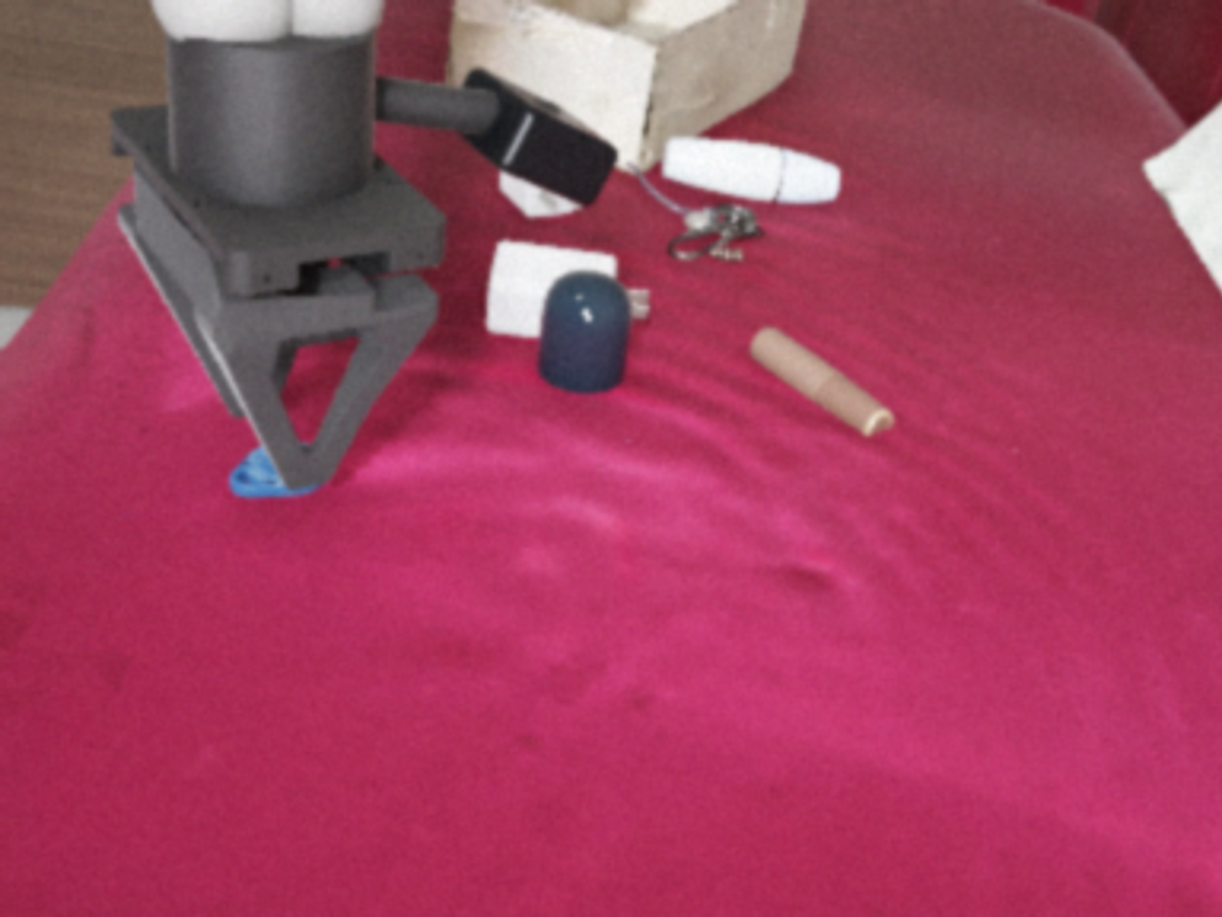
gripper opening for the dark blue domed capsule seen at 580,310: 3 cm.
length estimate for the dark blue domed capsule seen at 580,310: 5 cm.
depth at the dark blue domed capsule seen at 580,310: 57 cm.
